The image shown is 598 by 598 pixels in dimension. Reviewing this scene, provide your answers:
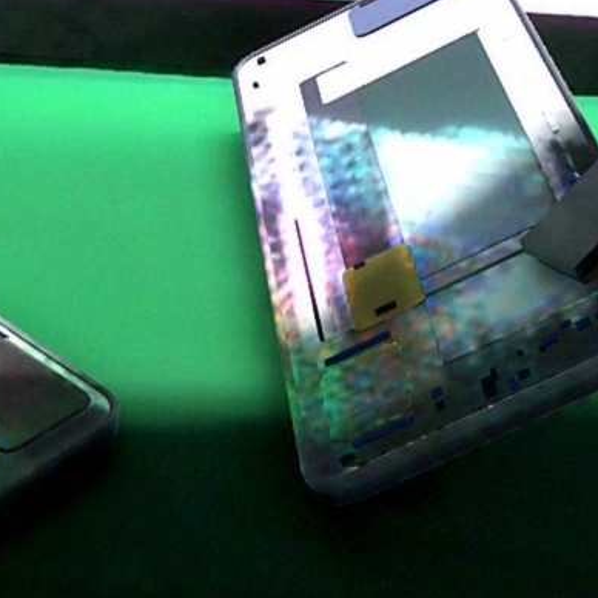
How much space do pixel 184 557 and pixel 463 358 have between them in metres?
0.064

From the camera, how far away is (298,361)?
0.963ft

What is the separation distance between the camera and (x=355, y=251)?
309 millimetres

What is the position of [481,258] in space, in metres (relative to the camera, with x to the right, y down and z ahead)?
(0.038, -0.008, 0.289)

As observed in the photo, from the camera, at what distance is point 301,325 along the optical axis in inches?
11.84

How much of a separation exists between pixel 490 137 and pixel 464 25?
50mm

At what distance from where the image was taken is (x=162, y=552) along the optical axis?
0.267m

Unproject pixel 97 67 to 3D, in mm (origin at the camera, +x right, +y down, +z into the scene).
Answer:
(-60, -69, 419)

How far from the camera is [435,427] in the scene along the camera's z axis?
0.261m

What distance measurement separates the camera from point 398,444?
0.263 m

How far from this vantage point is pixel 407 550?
276 millimetres

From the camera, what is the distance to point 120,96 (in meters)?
0.407

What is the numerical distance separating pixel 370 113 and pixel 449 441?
0.112 metres

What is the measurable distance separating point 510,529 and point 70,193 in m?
0.147

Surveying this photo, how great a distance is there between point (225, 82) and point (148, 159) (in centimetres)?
5.4

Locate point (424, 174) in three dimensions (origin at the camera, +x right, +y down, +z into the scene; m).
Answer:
(0.029, -0.028, 0.317)

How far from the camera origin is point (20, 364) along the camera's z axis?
0.291m

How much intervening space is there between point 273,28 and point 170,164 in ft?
0.227
